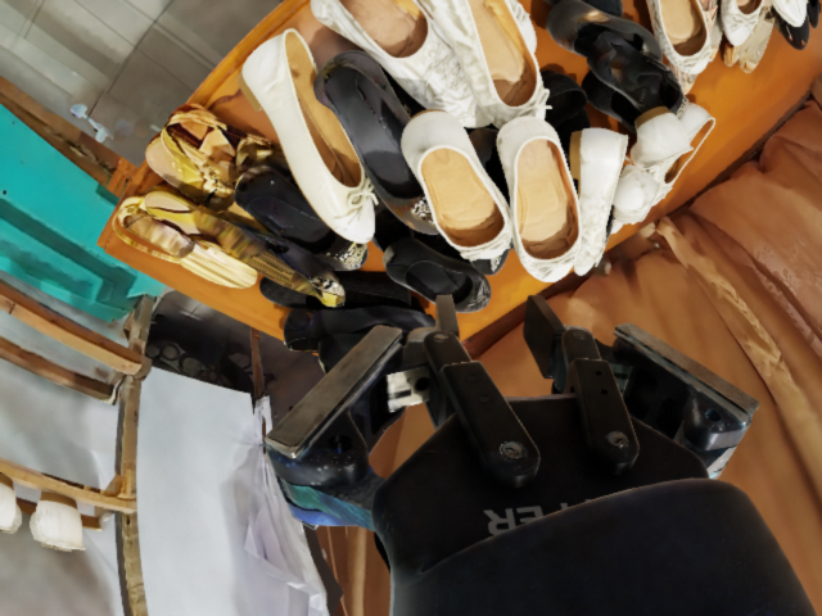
The distance from the camera to the cream flat at pixel (281, 59) is 27.0 centimetres.
Measured along the approach axis, the fingertips are short of the white ballet flat at pixel (483, 227) by 30.1 centimetres.
Of the spot at (236, 194) and the spot at (597, 89), the one closer to the gripper's fingertips is the spot at (236, 194).
With respect to the gripper tips, the lateral displacement of the shoe at pixel (224, 238) is 26.8 centimetres to the left.
The shoe at pixel (224, 238) sits 41.6 centimetres from the camera.
